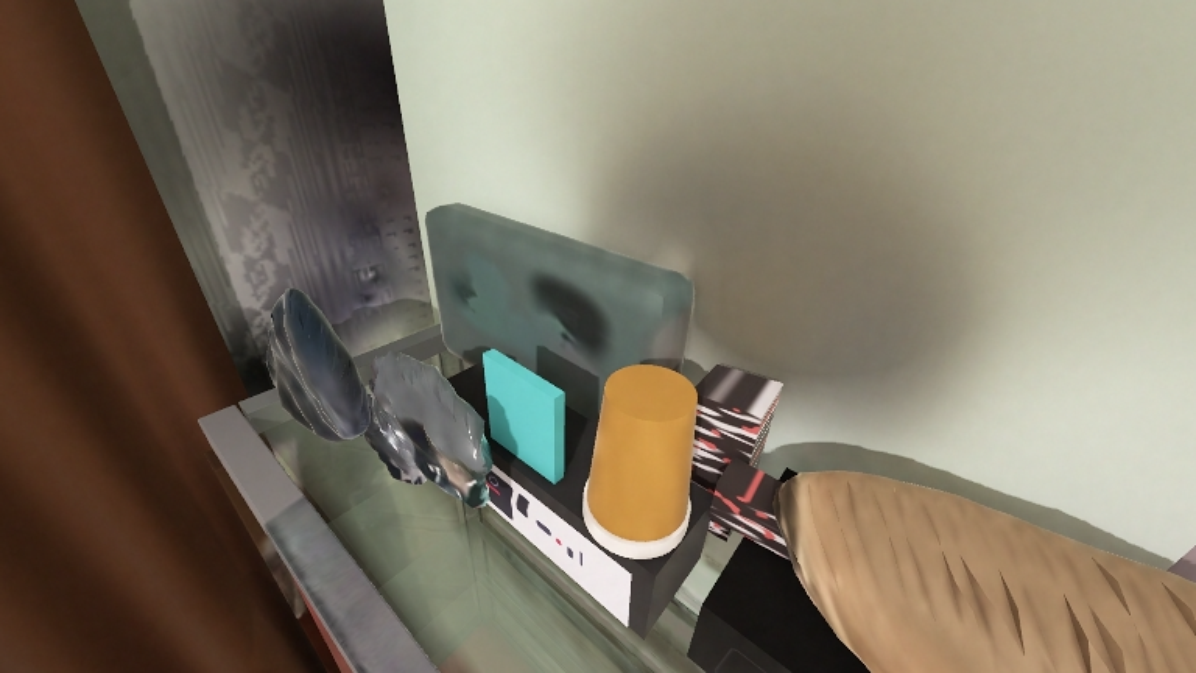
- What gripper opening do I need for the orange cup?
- 3.2 inches
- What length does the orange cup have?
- 6.4 inches
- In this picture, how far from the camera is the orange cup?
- 12.7 inches
